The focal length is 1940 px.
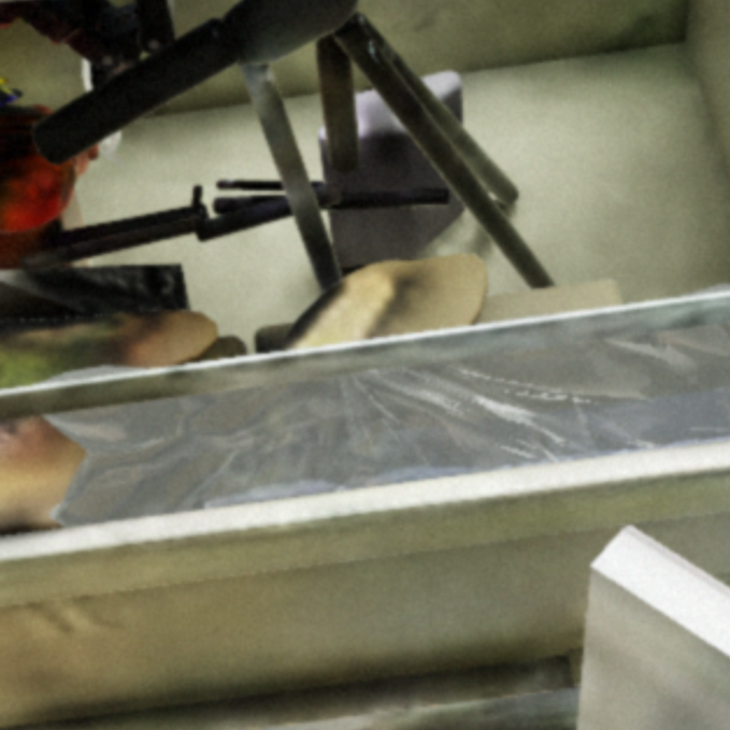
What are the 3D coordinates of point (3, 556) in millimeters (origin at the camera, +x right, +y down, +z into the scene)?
(-109, 58, 578)

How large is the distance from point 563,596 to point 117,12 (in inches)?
10.88

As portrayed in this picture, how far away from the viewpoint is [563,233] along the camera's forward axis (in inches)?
33.08

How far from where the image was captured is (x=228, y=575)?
0.601 meters

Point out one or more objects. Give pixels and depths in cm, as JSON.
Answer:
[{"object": "small black tripod", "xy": [256, 29], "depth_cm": 62.8}]

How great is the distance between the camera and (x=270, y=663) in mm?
665

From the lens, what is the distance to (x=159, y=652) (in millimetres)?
649

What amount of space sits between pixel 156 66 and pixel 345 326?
0.108 metres

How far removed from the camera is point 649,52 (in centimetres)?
89.8

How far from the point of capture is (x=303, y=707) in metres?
0.679

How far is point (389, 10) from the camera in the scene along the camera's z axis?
85.9cm

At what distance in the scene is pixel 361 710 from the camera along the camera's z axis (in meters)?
0.678

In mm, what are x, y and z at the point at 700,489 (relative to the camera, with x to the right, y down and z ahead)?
(101, 38, 594)
